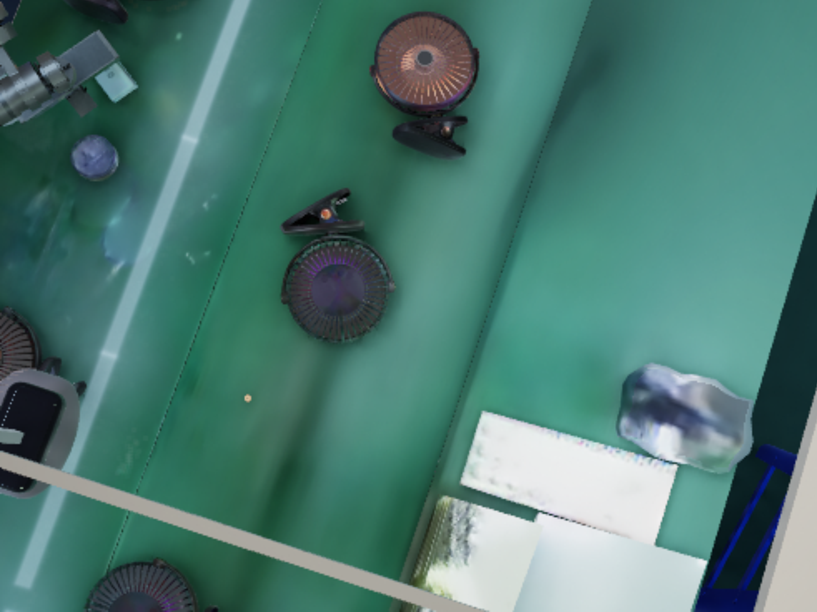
**Question:** Along its longest axis, how long is the thin white slab at pixel <606, 489>? Reply in plain English.
**Answer:** 0.29m.

**Question:** Judging by the image, how wide do you think the thin white slab at pixel <606, 489> is? Reply in plain English.
**Answer:** I'd estimate 0.12m.

**Question:** please estimate depth for the fan at pixel <408, 77>
Reply in plain English.
**Answer:** Somewhere near 2.11m.

